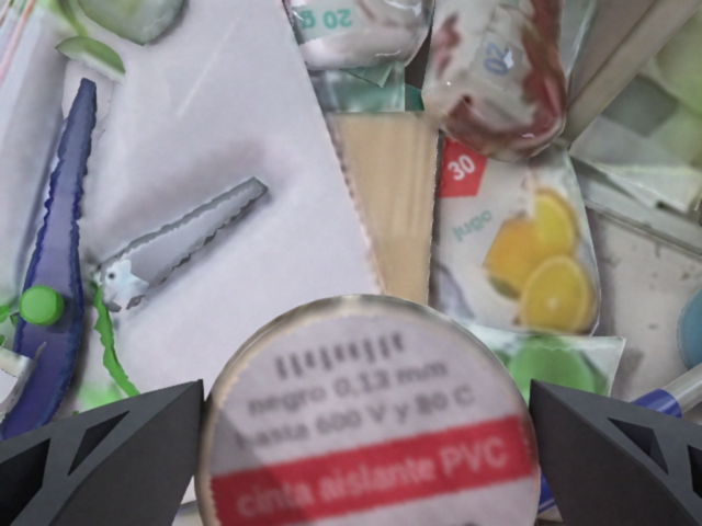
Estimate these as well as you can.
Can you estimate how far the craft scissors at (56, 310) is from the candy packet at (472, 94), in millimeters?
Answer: ~154 mm
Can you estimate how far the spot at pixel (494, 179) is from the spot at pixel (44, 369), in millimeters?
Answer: ~168 mm
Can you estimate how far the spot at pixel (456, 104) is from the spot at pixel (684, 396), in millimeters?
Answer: ~129 mm
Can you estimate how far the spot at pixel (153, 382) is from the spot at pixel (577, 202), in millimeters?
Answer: ~163 mm
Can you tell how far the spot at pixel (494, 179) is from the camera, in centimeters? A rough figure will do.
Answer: ~26 cm
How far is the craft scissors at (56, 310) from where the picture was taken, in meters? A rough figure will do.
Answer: ~0.24 m
